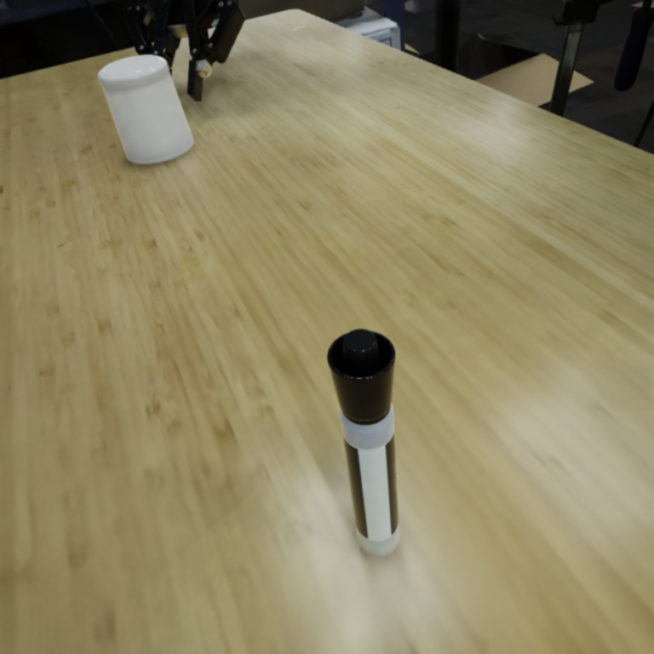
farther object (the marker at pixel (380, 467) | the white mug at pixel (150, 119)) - the white mug
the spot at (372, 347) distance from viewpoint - 13.2 centimeters
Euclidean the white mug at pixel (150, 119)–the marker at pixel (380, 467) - 44.7 centimeters
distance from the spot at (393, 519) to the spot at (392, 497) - 1.7 centimeters
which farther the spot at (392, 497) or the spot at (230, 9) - the spot at (230, 9)
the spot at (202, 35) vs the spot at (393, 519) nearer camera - the spot at (393, 519)
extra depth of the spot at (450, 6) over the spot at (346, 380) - 106.9 centimeters
